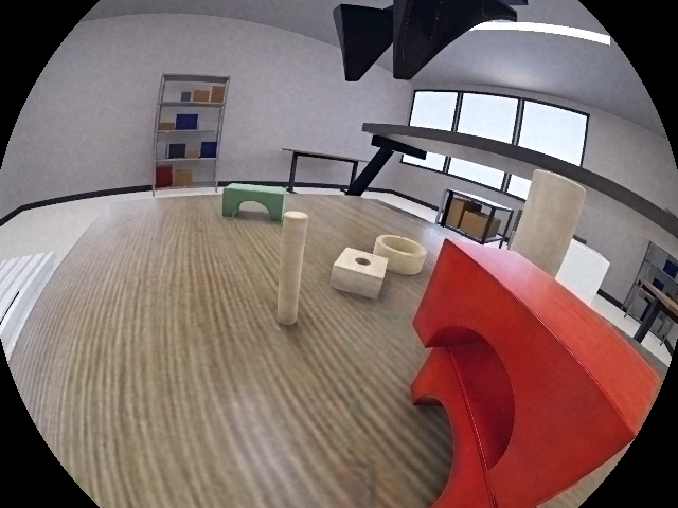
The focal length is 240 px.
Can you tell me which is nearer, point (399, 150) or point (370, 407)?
point (370, 407)

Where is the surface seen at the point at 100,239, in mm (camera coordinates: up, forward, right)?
(12, 126, -193)

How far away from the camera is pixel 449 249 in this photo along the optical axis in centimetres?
5.5

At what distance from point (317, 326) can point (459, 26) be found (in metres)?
0.20

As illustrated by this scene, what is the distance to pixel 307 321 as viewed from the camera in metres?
0.11

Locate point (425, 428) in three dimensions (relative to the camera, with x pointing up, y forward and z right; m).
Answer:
(-0.059, 0.063, 0.029)

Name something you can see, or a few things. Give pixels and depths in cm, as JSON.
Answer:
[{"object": "green arch", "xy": [274, 202], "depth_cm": 21.7}, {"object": "tall cylinder", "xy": [561, 211], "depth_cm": 6.8}, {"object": "red arch", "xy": [477, 290], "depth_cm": 4.3}, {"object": "thin wooden peg", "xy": [289, 264], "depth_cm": 8.8}, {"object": "small square block", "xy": [362, 273], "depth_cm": 12.9}, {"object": "wooden ring", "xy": [402, 249], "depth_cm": 19.7}]

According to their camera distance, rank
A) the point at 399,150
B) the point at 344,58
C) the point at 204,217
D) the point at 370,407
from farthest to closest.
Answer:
the point at 399,150 > the point at 204,217 > the point at 344,58 > the point at 370,407

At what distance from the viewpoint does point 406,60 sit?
106mm

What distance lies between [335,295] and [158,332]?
0.299ft

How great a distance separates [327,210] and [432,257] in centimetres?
14.6

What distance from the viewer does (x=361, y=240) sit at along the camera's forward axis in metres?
0.22

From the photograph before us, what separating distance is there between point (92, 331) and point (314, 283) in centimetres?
12.2

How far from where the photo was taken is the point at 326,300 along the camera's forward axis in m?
0.12

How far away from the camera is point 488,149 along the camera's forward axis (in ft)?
0.72

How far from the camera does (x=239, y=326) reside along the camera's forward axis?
94mm

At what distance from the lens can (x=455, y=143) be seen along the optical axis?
0.25m

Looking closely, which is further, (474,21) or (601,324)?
(474,21)
